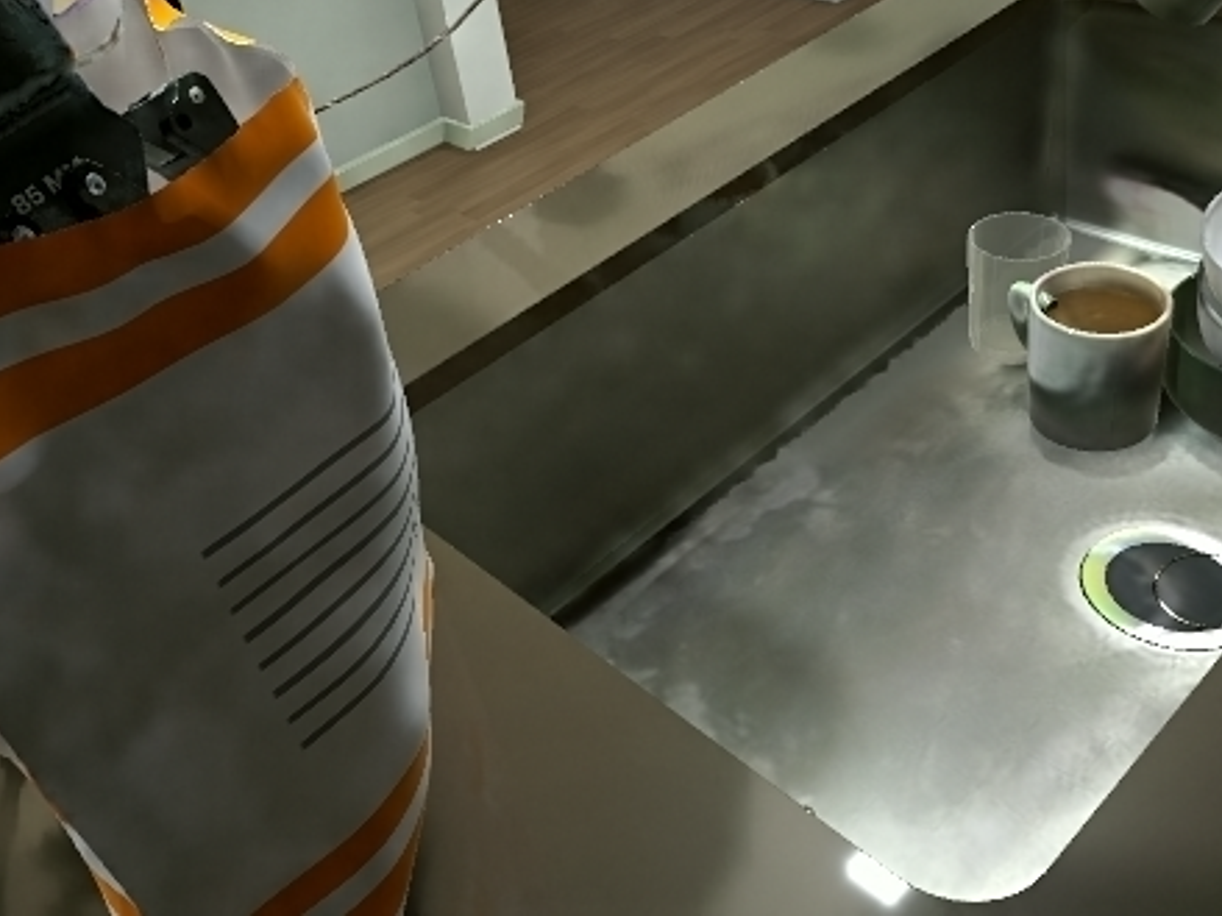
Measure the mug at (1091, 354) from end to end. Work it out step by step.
True span ≈ 13.1 cm
Edges: (1091, 262), (1091, 451)
Span in the image = 451 − 262 = 189 px
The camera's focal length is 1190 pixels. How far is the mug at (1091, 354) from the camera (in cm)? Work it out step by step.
Distance from the camera = focal length × true span / span in the image = 1190 × 13.1 / 189 = 82.5 cm
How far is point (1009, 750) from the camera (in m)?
0.656
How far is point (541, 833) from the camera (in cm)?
41.5
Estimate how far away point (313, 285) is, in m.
0.295
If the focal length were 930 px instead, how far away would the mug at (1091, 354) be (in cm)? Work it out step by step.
Distance from the camera = focal length × true span / span in the image = 930 × 13.1 / 189 = 64.5 cm
